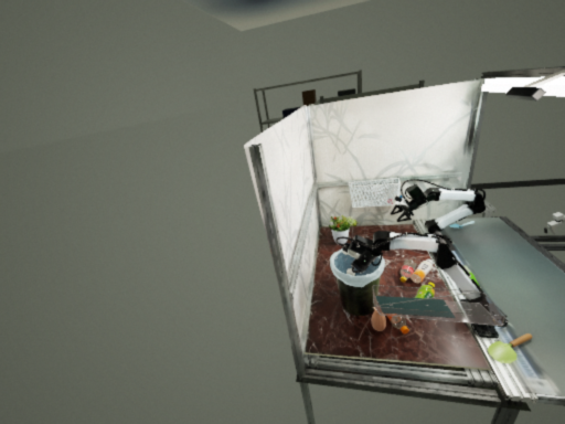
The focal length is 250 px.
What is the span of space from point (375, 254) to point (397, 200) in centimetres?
59.3

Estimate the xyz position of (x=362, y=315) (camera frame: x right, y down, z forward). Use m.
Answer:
(0.394, 0.509, 1.228)

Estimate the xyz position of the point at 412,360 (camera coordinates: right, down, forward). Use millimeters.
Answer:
(524, 600, 1006)

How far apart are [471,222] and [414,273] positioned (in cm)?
78.8

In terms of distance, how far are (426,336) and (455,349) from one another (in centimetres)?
10.6

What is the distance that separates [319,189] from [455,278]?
1105 mm

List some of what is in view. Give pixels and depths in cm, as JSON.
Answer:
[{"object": "white flower pot", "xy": [342, 230], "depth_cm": 175.8}]

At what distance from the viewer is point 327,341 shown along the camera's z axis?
1.137 m

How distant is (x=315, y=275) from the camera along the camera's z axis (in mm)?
1544

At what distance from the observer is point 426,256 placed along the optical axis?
154.4cm

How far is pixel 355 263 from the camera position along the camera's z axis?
3.833 ft

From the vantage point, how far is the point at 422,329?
111.9 centimetres

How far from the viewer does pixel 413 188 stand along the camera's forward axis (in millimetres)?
1515

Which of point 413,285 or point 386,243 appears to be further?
point 413,285

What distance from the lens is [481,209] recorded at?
56.31 inches

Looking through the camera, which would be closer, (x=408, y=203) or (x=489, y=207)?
(x=408, y=203)

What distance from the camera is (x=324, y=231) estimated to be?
6.537 ft
